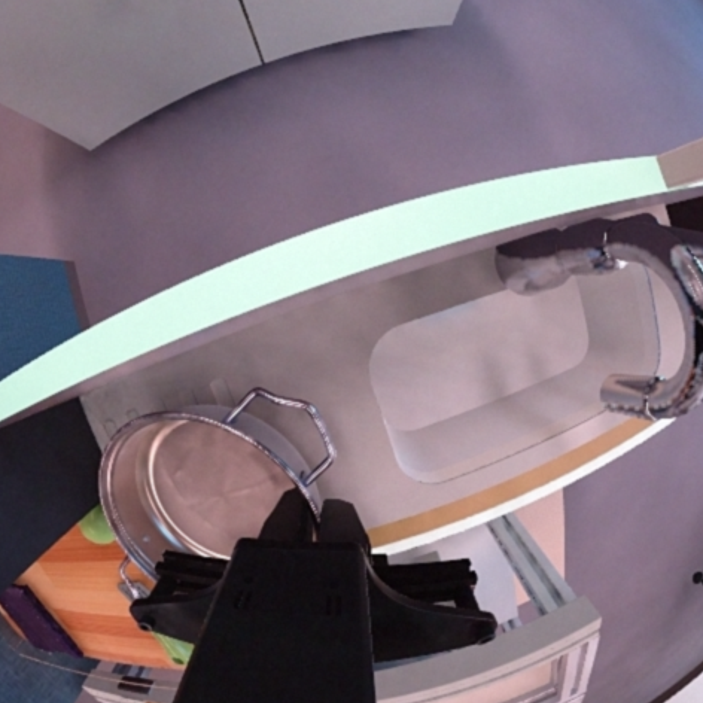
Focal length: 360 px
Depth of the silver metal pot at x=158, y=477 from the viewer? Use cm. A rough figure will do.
About 14 centimeters.
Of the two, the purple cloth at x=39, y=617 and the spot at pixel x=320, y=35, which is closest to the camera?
The purple cloth at x=39, y=617.
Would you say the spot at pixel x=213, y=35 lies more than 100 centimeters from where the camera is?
No.
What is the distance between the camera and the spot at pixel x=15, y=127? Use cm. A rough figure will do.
About 58 centimeters.
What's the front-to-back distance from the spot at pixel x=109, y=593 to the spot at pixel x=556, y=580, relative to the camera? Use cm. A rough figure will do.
About 13 centimeters.
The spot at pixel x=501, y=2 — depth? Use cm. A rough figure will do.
About 57 centimeters.
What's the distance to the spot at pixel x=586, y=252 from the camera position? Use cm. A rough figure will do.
About 9 centimeters.
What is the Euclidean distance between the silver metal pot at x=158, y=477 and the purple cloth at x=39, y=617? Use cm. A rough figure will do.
About 30 centimeters.
